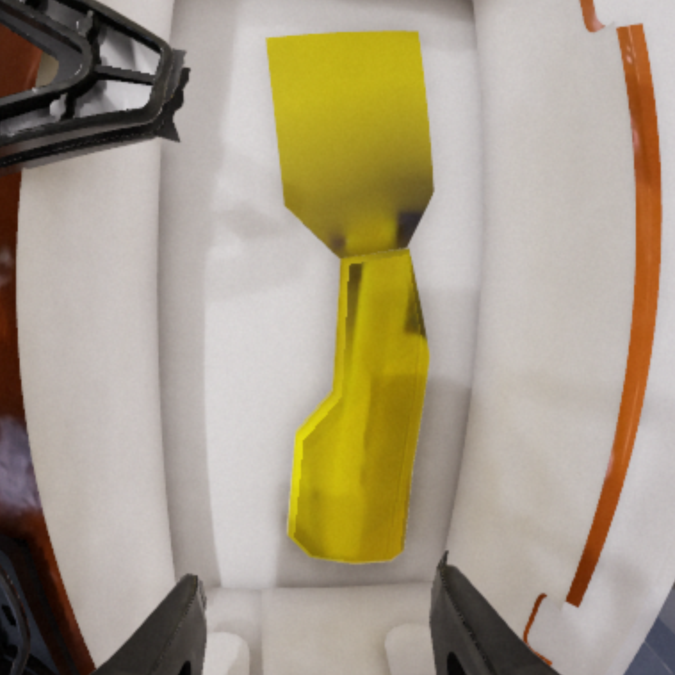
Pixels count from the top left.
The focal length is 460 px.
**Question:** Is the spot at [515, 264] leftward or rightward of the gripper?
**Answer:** right

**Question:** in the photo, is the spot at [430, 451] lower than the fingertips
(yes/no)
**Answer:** no

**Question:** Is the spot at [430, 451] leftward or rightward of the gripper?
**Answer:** right

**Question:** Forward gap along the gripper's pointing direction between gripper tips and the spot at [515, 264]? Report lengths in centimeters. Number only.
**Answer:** 7.4

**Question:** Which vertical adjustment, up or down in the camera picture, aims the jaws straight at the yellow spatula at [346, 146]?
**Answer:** up

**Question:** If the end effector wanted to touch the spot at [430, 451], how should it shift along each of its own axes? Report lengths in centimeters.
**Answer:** right: 4.5, down: 2.0, forward: 8.0

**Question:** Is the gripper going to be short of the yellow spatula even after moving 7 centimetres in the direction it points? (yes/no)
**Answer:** yes

